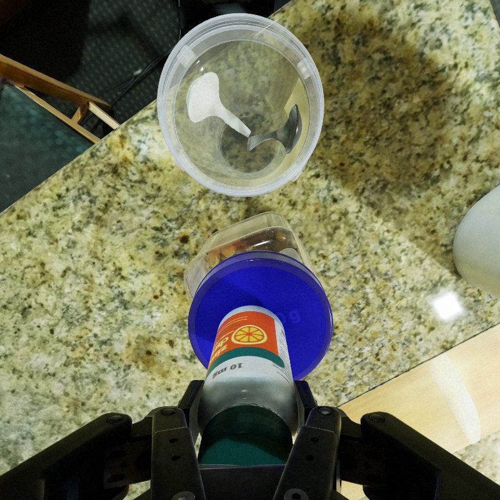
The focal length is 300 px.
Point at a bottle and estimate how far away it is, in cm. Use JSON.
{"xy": [257, 350], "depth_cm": 15.8}
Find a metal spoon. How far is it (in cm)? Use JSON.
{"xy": [291, 130], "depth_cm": 23.8}
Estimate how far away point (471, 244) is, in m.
0.356
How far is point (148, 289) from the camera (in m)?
0.405
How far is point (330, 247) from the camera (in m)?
0.393
